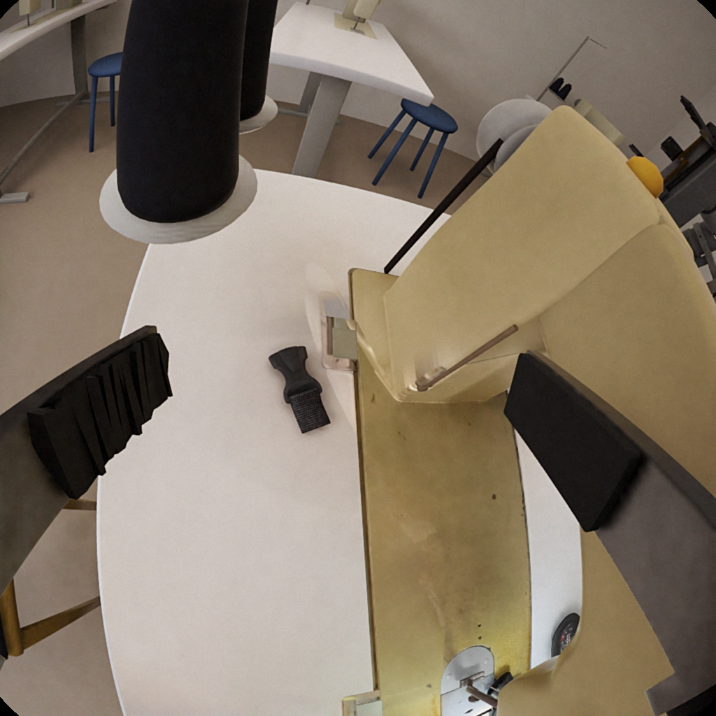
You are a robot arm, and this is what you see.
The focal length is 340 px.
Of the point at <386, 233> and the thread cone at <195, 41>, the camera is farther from the point at <386, 233>.
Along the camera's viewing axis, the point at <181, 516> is 19.8 centimeters out.
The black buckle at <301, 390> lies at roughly 26.4 centimeters from the camera.
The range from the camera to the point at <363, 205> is 39.1 centimeters.
